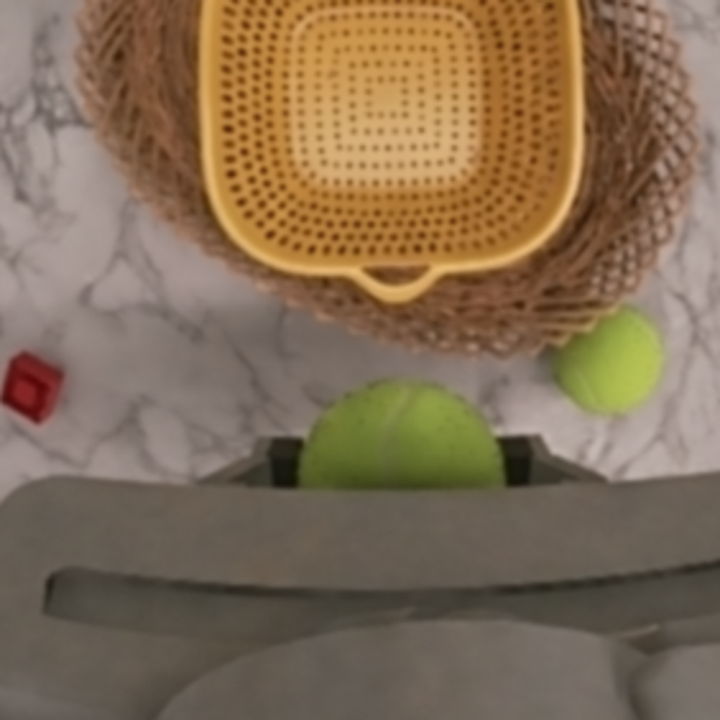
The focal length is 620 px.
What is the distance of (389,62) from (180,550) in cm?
26.0

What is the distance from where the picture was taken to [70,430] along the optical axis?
14.62 inches

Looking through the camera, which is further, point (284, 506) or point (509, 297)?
point (509, 297)

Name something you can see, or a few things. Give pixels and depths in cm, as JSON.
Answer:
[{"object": "red block", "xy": [31, 391], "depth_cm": 33.9}]

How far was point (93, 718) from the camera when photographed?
81 millimetres

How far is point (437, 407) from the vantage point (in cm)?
17.0

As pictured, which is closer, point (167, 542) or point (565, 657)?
point (565, 657)

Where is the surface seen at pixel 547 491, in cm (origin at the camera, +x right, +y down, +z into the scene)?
(4.4, 3.2, 14.1)

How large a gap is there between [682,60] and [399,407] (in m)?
0.292

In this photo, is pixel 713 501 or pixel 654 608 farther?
pixel 713 501

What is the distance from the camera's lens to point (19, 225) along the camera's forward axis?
332 millimetres

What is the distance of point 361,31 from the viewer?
0.966 feet

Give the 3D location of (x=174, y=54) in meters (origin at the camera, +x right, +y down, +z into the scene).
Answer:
(-0.099, -0.158, 0.291)

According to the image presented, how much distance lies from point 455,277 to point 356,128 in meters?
0.096

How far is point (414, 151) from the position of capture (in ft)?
1.002

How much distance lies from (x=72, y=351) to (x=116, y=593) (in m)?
0.281

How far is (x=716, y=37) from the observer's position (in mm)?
297

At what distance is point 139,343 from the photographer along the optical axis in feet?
1.160
